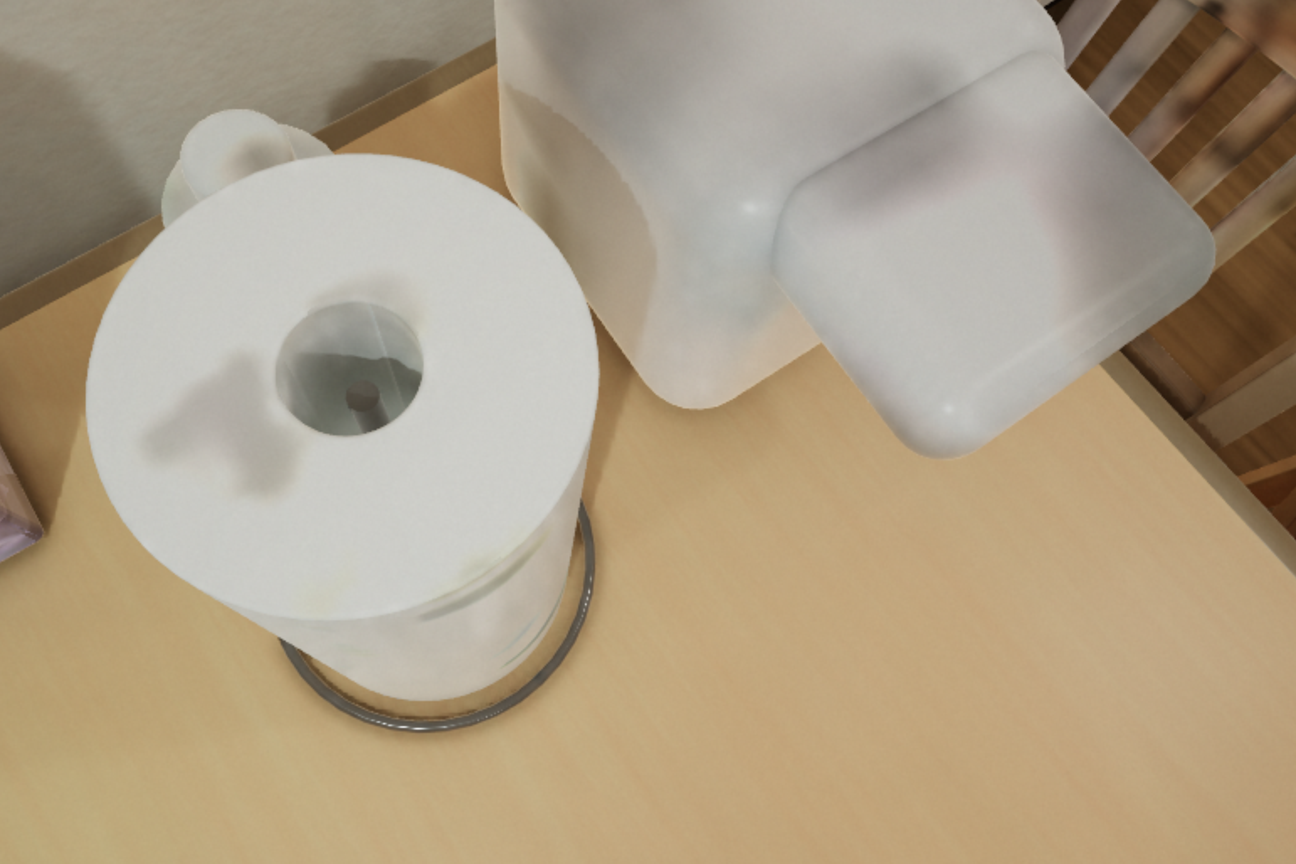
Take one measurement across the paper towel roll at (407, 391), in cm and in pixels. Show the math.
Real size ~ 13.4 cm
Endpoints: (227, 606), (542, 231)
Size in pixels = sqrt((542 - 227)**2 + (606 - 231)**2) = 490 px
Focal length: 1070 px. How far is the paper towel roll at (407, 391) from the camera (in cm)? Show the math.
Depth = focal length * real size / size in pixels = 1070 * 13.4 / 490 = 29.3 cm
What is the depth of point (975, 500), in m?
0.607
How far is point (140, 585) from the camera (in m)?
0.542
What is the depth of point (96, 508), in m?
0.554
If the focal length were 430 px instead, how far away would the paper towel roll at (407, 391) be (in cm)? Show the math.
Depth = focal length * real size / size in pixels = 430 * 13.4 / 490 = 11.8 cm
